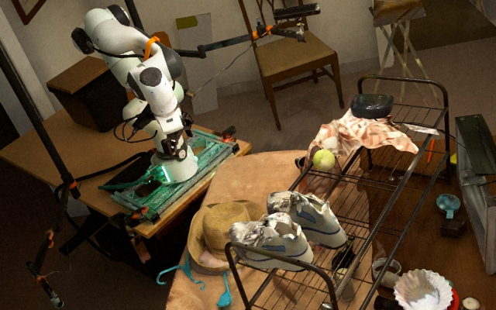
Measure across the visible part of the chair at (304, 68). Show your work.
Real size ≈ 49.8 cm
Edges: (262, 83), (337, 57)
Size in the image = √((337 - 262)² + (83 - 57)²) = 79 px
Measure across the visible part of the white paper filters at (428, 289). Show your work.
Real size ≈ 14.8 cm
Edges: (394, 289), (450, 289)
Size in the image = 450 - 394 = 56 px
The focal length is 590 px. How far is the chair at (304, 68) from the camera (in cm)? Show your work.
Distance from the camera = focal length · real size / size in the image = 590 · 49.8 / 79 = 371.9 cm
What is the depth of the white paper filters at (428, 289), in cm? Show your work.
Distance from the camera = focal length · real size / size in the image = 590 · 14.8 / 56 = 155.9 cm
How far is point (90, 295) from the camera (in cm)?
309.0
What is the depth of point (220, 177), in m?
2.336
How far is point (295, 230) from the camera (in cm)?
140.5
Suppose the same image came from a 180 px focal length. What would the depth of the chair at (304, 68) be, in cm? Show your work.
Distance from the camera = focal length · real size / size in the image = 180 · 49.8 / 79 = 113.5 cm
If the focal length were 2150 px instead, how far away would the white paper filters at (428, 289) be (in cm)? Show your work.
Distance from the camera = focal length · real size / size in the image = 2150 · 14.8 / 56 = 568.2 cm
